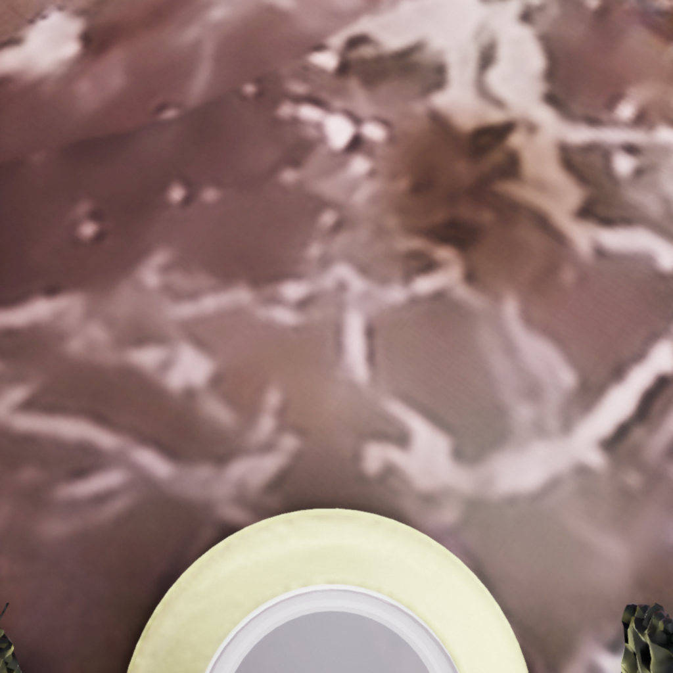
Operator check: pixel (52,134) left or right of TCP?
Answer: left
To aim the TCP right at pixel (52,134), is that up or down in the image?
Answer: up
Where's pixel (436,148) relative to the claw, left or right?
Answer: right
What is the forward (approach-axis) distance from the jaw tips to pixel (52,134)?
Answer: 9.3 cm
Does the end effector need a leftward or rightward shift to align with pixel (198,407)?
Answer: left
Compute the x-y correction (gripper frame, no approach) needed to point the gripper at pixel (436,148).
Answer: right: 2.6 cm, up: 4.7 cm
